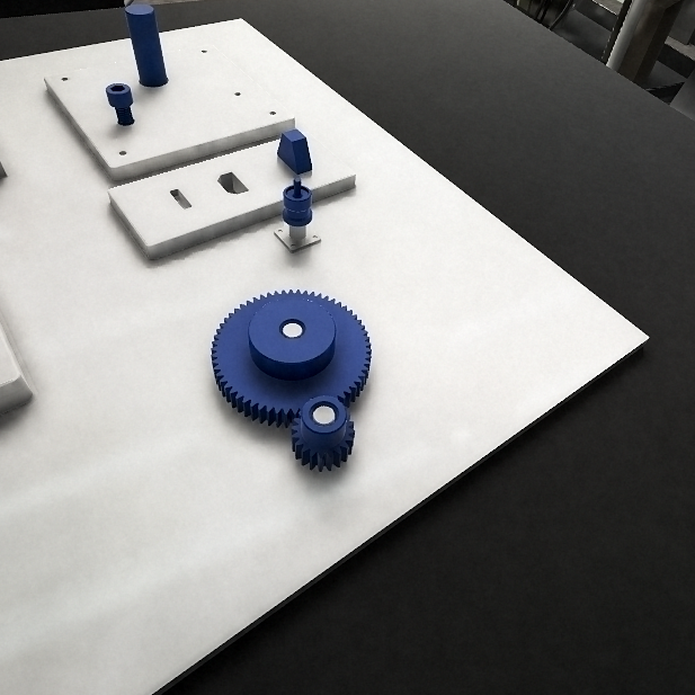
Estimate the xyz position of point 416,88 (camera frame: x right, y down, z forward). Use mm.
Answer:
(50, -187, 399)

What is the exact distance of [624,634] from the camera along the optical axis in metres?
0.18

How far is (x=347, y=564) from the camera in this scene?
18.9cm

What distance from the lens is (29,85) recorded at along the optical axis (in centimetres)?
35.3

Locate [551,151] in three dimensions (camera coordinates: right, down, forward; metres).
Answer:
(0.133, -0.128, 0.359)

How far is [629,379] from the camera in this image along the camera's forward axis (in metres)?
0.24

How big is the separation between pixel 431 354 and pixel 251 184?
0.13 m

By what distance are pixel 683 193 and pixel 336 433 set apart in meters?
0.29

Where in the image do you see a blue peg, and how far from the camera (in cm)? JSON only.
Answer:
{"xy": [144, 37], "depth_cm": 32.4}

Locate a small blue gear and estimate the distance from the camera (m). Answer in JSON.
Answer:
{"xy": [318, 445], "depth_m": 0.194}

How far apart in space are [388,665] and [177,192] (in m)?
0.23

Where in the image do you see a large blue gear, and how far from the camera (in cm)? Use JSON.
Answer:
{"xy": [290, 377], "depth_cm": 21.2}

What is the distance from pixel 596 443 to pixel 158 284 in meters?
0.20

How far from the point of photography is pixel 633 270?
29.0cm

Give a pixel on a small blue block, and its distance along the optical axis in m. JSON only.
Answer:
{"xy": [297, 145], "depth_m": 0.290}

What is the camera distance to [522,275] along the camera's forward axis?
273 mm

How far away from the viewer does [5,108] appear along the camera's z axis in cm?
33.4

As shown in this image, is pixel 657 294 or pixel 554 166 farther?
pixel 554 166

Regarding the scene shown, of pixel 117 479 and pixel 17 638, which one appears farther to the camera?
pixel 117 479

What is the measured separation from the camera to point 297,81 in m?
0.38

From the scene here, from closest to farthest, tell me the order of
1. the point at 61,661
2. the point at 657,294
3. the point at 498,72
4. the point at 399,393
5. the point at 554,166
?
the point at 61,661
the point at 399,393
the point at 657,294
the point at 554,166
the point at 498,72

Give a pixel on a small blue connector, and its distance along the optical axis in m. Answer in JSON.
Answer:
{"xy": [291, 197], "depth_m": 0.259}
